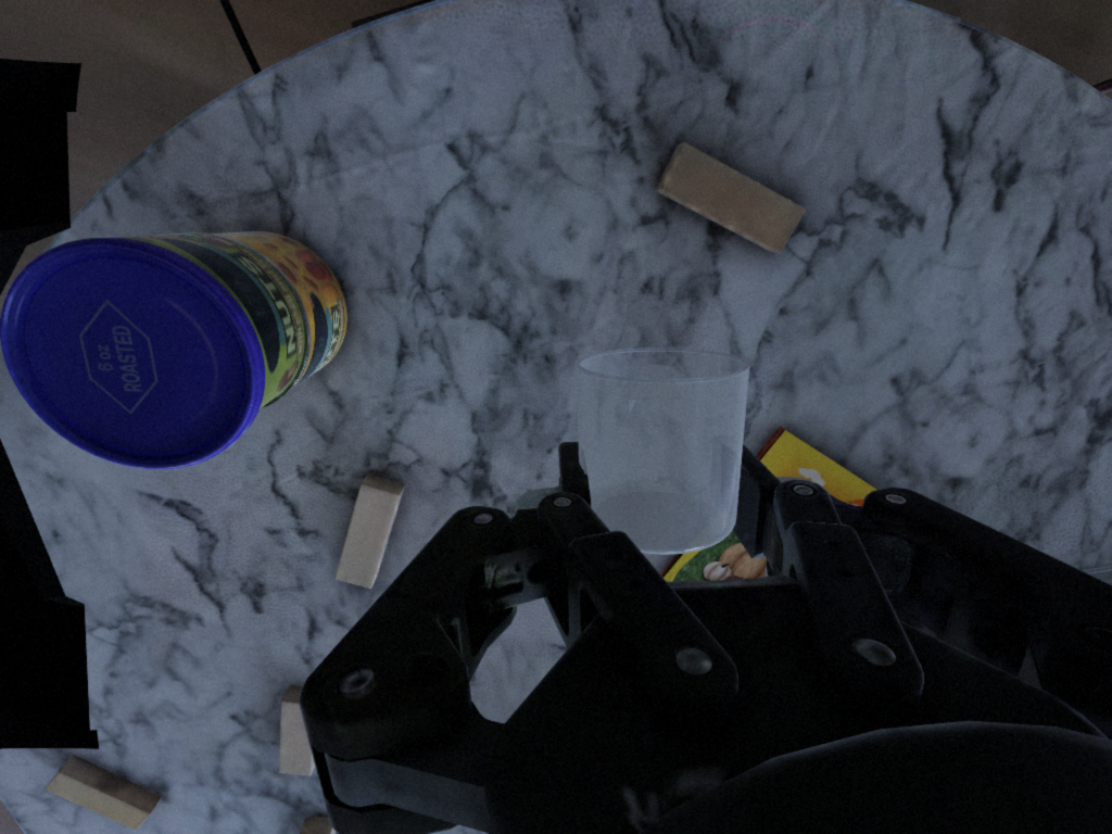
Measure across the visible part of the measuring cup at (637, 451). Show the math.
Actual size ≈ 4.2 cm
Endpoints: (579, 451), (742, 451)
Size in the image = 742 − 579 = 163 px
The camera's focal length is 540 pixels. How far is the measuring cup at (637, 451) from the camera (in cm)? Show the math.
Distance from the camera = focal length × actual size / size in the image = 540 × 4.2 / 163 = 13.9 cm
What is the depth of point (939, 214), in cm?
30.5
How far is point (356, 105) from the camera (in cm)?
27.8
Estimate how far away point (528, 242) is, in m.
0.303
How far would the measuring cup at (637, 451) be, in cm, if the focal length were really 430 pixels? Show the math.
Distance from the camera = focal length × actual size / size in the image = 430 × 4.2 / 163 = 11.1 cm
